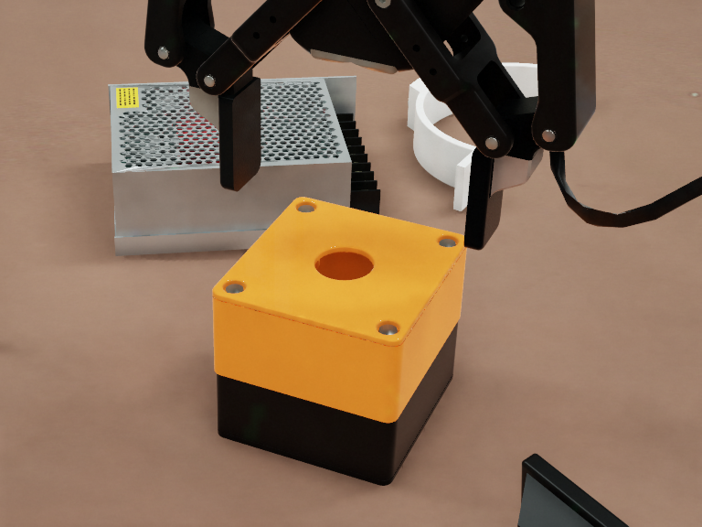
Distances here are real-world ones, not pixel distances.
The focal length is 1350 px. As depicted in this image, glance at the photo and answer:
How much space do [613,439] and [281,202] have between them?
0.625 ft

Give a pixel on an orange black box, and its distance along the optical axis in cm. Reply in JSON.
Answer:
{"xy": [302, 302], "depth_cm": 47.2}

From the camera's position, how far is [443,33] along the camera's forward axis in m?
0.423

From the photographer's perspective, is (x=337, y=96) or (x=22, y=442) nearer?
(x=22, y=442)

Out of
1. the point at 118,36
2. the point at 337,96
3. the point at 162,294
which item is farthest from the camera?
the point at 118,36

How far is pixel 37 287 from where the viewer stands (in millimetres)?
592

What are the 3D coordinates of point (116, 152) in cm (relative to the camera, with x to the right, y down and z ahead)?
(-10.6, -5.0, 61.0)

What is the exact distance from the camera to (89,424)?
51.4cm

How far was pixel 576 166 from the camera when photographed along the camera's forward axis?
0.704 metres

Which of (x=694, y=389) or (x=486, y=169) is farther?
(x=694, y=389)

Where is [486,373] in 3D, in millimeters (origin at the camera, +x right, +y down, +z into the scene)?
(55, 45, 550)

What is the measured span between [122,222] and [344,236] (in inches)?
5.52

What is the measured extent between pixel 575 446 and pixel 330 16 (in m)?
0.192

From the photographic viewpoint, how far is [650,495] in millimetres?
492

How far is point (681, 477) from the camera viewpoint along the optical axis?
0.501 m

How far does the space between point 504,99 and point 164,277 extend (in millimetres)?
214

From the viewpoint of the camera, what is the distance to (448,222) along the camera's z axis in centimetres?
65.1

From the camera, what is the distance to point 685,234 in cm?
64.9
